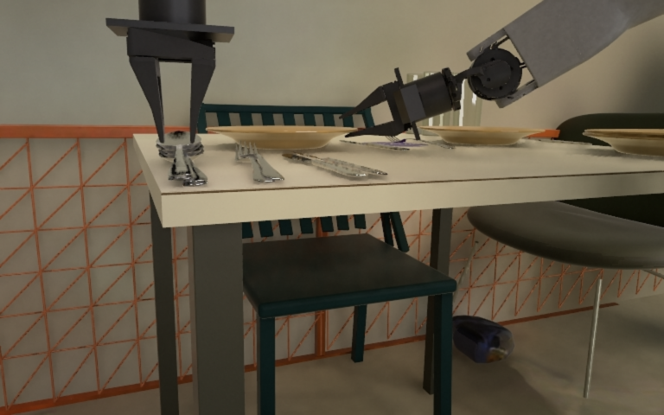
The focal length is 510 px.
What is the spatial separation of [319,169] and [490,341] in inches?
49.25

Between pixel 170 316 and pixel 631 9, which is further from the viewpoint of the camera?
pixel 170 316

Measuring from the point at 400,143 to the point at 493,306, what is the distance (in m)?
1.168

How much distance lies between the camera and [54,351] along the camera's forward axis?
132.1 centimetres

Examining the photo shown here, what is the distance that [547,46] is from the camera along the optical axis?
0.631 metres

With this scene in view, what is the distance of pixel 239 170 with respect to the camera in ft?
1.536

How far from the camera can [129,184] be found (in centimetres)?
131.5

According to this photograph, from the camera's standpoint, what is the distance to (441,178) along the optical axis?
1.438 ft

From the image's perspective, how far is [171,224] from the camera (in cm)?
35.0

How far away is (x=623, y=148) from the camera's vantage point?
2.409ft

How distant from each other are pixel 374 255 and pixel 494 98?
65.5cm

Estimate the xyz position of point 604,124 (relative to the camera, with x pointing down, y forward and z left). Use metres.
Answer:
(-0.271, 1.657, -0.894)

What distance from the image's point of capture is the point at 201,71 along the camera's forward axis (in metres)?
0.435

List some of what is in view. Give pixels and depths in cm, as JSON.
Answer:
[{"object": "tan plate", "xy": [502, 137], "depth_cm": 86.4}, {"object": "dark green slatted chair", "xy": [310, 264], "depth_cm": 118.1}, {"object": "dark bag", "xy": [476, 347], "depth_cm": 153.6}]

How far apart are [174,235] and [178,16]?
40.59 inches

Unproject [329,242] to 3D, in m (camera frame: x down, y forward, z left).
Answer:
(0.096, 1.381, 0.006)

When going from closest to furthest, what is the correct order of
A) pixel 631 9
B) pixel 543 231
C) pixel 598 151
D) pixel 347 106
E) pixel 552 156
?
pixel 631 9, pixel 552 156, pixel 598 151, pixel 543 231, pixel 347 106
